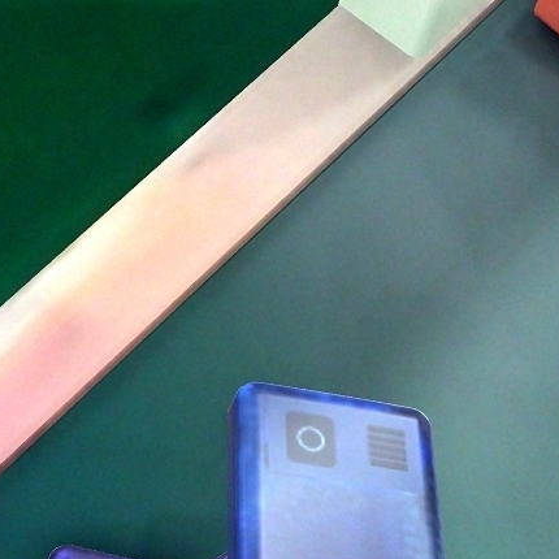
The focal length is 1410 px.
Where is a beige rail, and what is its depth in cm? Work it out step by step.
Location: (313, 113)
Endpoints: (8, 300), (89, 391)
Apparent span = sqrt((89 - 8)**2 + (391 - 300)**2) = 122 px
Physical span ~ 3.9 cm
Depth = focal length * physical span / apparent span = 1410 * 3.9 / 122 = 45.1 cm
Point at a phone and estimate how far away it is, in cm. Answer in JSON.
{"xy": [360, 538], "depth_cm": 35.1}
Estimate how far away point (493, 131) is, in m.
0.481
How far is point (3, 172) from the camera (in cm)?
47.1
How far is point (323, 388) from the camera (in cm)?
43.9
